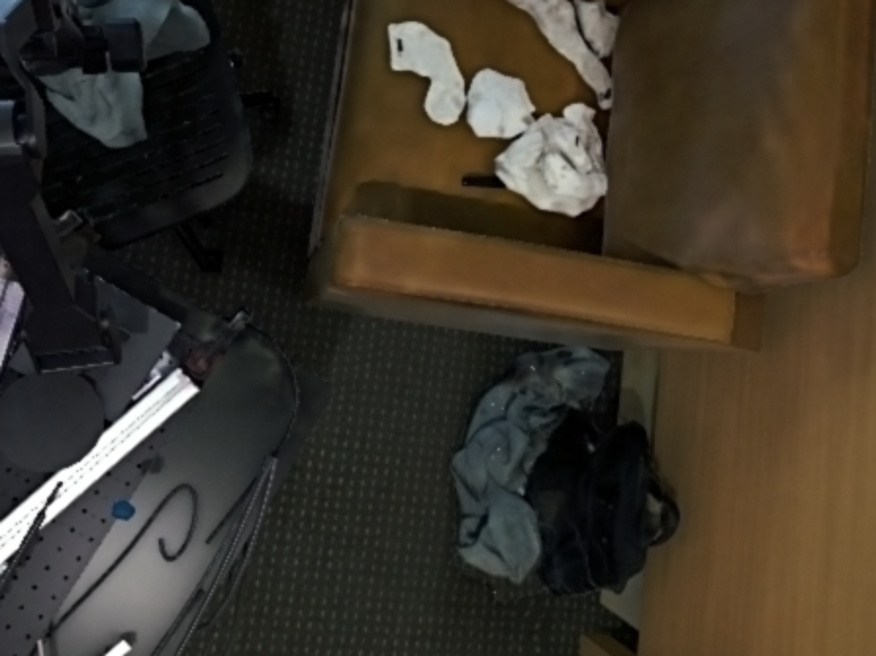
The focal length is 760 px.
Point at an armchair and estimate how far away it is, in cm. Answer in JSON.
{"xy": [782, 155], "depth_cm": 112.7}
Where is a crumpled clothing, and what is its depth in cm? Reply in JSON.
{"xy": [485, 451], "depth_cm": 177.1}
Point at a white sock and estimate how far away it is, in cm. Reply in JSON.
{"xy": [502, 98], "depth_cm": 138.2}
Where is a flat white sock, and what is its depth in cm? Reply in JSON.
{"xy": [428, 46], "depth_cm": 138.4}
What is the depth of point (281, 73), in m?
1.788
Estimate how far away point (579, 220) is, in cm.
146.0
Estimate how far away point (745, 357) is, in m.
1.416
